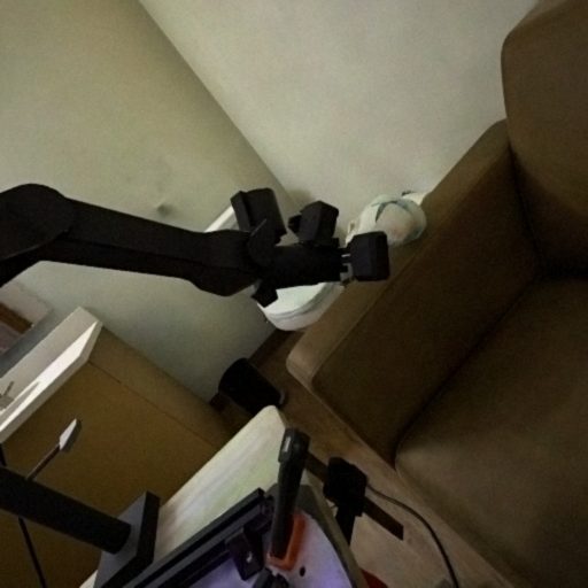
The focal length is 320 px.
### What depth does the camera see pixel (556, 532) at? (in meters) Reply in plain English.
Seen from the camera, pixel (556, 532) lies at a depth of 0.373 m.

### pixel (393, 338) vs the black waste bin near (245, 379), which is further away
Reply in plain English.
From the camera's viewpoint, the farther of pixel (393, 338) and the black waste bin near (245, 379) is the black waste bin near (245, 379).

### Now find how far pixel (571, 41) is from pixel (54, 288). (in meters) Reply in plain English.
The real-world distance between pixel (54, 288) and pixel (571, 41) is approximately 1.855 m.

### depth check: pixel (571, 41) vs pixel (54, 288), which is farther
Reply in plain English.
Of pixel (571, 41) and pixel (54, 288), the camera is farther from pixel (54, 288).

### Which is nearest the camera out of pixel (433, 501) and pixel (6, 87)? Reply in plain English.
Comparing pixel (433, 501) with pixel (6, 87), the nearer to the camera is pixel (433, 501).

